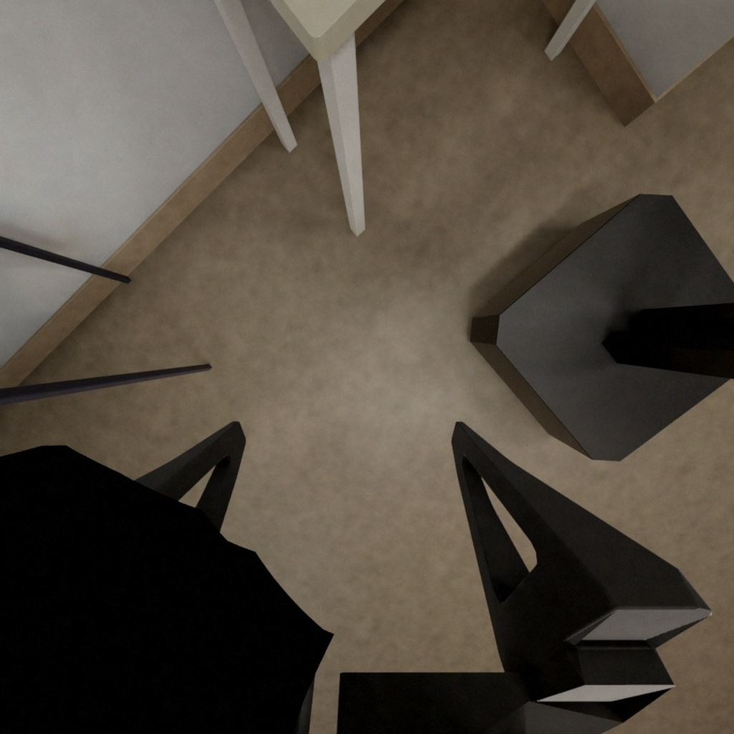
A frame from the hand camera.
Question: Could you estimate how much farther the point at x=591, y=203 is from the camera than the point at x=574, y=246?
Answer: 19.3 centimeters.

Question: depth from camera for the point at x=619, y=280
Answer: 75.9 centimeters.

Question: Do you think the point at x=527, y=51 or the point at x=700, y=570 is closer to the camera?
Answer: The point at x=527, y=51.

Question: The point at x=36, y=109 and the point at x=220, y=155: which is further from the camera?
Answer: The point at x=220, y=155.

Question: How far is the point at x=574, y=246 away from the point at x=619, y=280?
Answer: 15.6 centimeters.

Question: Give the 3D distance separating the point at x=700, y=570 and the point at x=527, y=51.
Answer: 215.8 centimeters.

